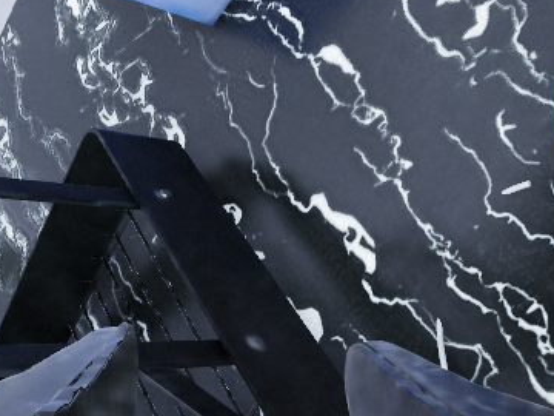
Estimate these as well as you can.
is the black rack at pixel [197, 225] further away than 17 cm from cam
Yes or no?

Yes

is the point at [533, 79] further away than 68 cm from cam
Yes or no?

No

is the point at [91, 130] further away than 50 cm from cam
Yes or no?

No

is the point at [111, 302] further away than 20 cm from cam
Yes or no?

Yes

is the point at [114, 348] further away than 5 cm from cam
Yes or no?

Yes

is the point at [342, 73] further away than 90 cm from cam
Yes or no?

No

